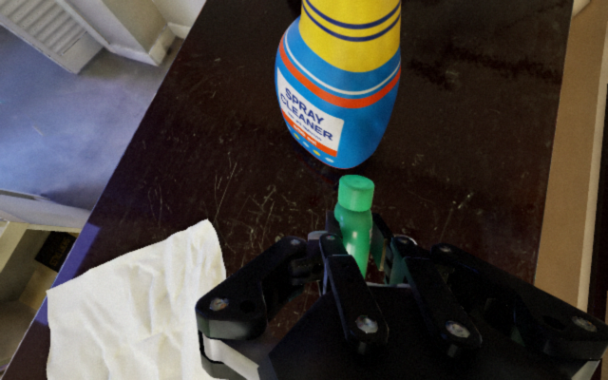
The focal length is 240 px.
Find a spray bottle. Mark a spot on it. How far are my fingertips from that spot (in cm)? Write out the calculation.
Where the fingertips would meet: at (351, 225), depth ≈ 17.0 cm
Spray bottle: at (355, 69), depth ≈ 14.2 cm
Forward = object depth - fingertip depth = 14.2 - 17.0 = -2.8 cm
Right of the fingertips ≈ -0.3 cm
Down from the fingertips ≈ -9.5 cm
Total distance = √(forward² + right² + down²) = √((-2.8)² + (-0.3)² + (-9.5)²) = 9.9 cm
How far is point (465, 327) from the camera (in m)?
0.069
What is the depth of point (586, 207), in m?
0.297
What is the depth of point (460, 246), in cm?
24.9
